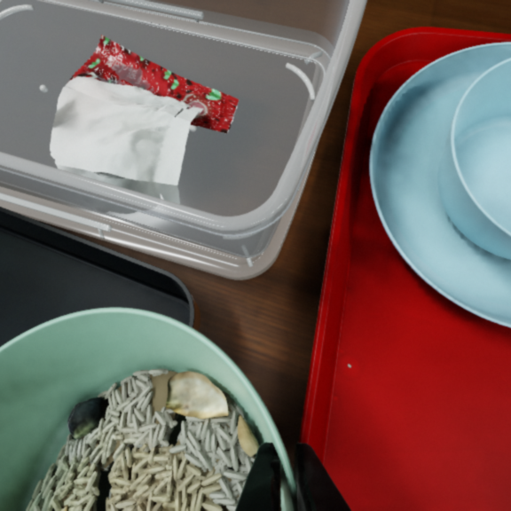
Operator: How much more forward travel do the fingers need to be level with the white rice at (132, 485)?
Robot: roughly 19 mm
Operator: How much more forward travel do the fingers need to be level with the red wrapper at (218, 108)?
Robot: roughly 175 mm
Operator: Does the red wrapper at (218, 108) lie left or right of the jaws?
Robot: left
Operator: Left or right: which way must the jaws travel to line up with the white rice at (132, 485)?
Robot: left
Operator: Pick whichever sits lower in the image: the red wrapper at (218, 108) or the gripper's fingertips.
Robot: the gripper's fingertips
